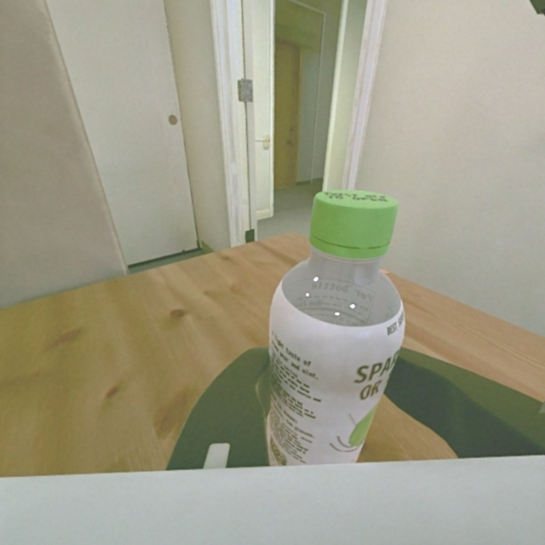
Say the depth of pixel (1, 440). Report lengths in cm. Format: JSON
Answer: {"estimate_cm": 24.0}
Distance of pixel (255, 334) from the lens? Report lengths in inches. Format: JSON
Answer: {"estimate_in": 14.6}
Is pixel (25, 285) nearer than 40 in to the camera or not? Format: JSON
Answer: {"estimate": true}
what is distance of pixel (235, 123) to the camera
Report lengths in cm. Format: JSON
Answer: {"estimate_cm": 140.6}
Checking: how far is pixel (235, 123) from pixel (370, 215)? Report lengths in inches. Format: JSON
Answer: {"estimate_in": 62.6}
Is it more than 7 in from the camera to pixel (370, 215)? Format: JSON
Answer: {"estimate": false}
